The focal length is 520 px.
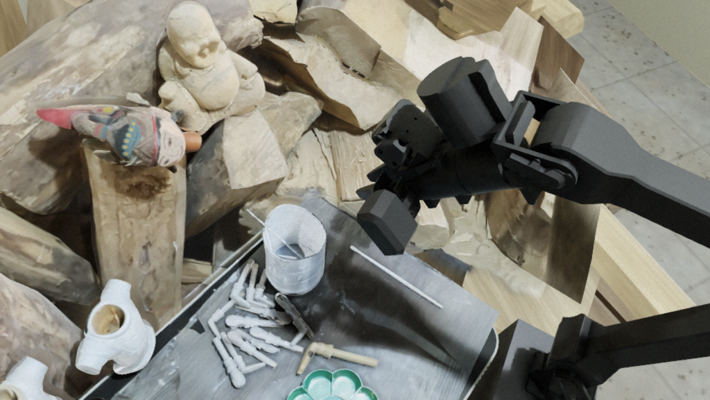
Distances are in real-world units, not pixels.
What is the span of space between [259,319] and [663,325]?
0.495m

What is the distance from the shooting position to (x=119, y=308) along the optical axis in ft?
2.019

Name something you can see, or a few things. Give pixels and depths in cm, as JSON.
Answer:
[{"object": "white puppet limb", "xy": [251, 289], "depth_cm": 75.2}, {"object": "thin white stick", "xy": [397, 276], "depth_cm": 80.4}, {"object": "white puppet torso", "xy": [111, 316], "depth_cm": 62.8}]

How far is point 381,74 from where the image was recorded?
993 millimetres

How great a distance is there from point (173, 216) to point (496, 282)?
672 mm

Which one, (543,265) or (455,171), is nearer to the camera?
(455,171)

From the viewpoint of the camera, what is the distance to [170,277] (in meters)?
0.833

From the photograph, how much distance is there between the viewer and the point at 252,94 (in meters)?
0.788

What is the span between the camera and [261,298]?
0.748 metres

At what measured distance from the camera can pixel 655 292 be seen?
1.004 meters

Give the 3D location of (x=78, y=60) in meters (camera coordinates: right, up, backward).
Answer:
(-0.371, 0.186, -0.701)

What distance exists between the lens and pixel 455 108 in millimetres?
444

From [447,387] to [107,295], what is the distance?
463 mm

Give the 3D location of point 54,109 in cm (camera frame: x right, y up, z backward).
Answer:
(-37.2, 11.2, -64.6)

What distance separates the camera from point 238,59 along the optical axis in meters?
0.766

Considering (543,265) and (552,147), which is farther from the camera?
(543,265)

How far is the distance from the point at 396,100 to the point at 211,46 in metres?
0.406
